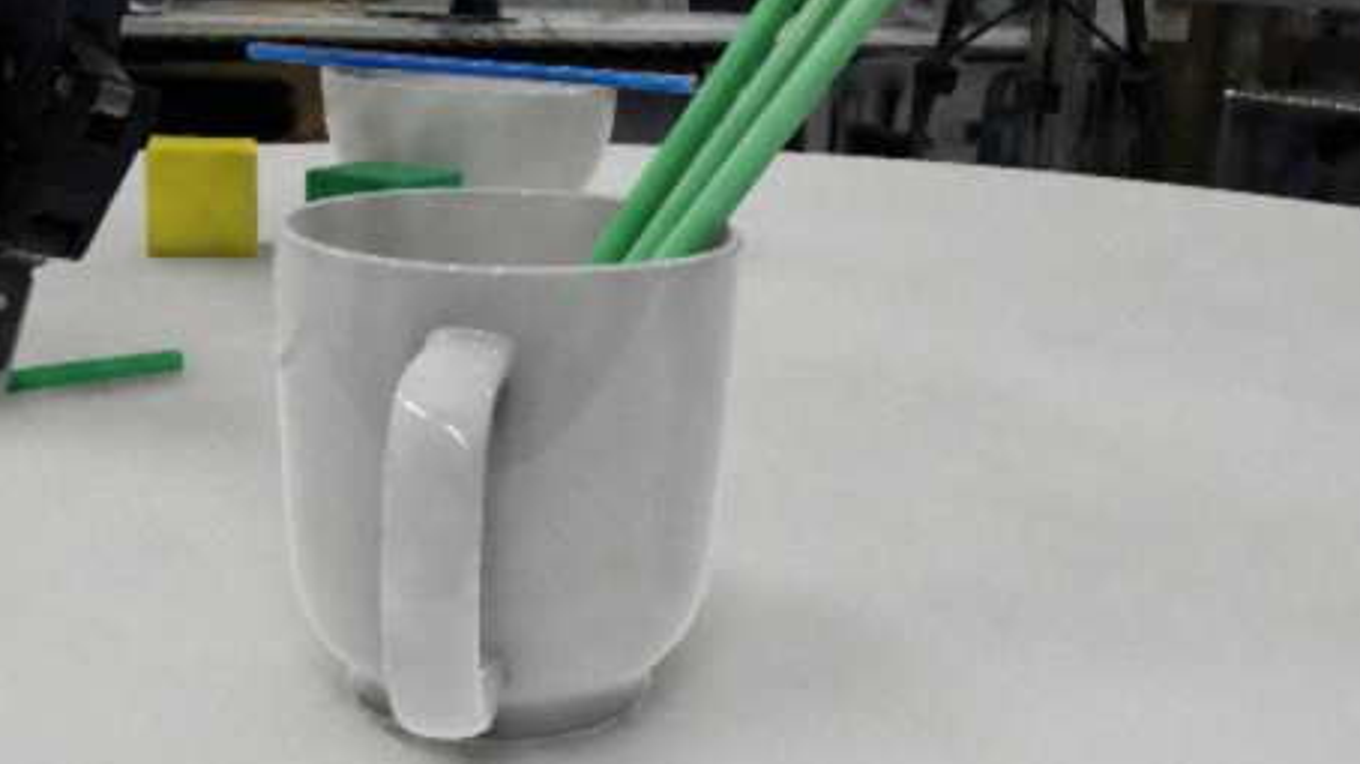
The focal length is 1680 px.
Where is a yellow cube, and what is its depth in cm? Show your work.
Position in the image: (211, 211)
Edges: (200, 137), (200, 256)
Size in the image = 256 - 137 = 119 px
Real size: about 5.6 cm
Distance = focal length * real size / size in the image = 1680 * 5.6 / 119 = 79.1 cm
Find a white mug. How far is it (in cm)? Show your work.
Position in the image: (483, 597)
Edges: (281, 465), (724, 465)
Size in the image = 724 - 281 = 443 px
Real size: about 8.4 cm
Distance = focal length * real size / size in the image = 1680 * 8.4 / 443 = 31.9 cm
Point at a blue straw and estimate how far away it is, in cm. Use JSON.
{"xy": [612, 82], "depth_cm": 83.9}
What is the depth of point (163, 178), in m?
0.766
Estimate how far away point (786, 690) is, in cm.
35.5
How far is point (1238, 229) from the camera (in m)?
1.059
